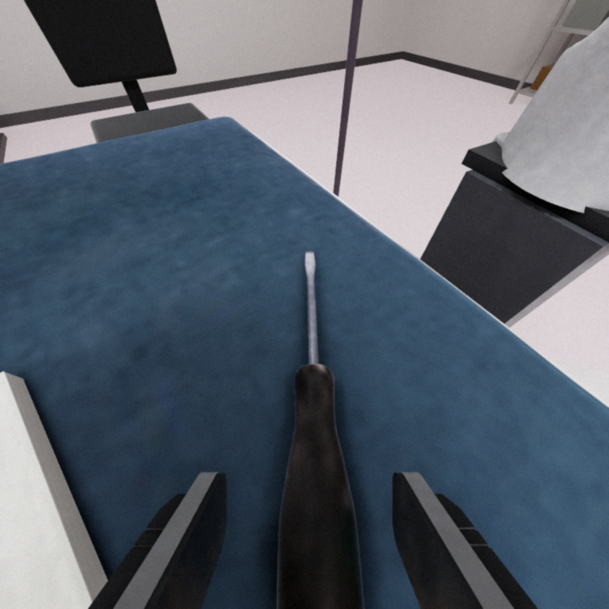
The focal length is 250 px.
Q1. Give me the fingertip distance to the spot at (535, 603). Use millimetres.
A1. The spot at (535, 603) is 97 mm away.

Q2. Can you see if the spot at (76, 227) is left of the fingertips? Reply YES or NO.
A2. YES

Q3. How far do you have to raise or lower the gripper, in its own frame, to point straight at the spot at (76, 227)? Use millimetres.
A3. Go 126 mm up.

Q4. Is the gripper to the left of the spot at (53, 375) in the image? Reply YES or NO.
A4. NO

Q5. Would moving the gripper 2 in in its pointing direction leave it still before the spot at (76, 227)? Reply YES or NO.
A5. YES

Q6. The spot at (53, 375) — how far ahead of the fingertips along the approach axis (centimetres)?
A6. The spot at (53, 375) is 6.6 cm ahead.

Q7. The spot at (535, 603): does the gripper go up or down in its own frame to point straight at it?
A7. It's down.

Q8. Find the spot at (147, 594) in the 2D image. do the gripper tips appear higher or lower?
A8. In the 2D image, the gripper tips appear higher than the spot at (147, 594).

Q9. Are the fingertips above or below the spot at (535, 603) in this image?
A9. In the image, the fingertips are above the spot at (535, 603).

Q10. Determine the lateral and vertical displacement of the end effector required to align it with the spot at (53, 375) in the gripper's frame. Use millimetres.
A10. It's 141 mm left and 20 mm up.

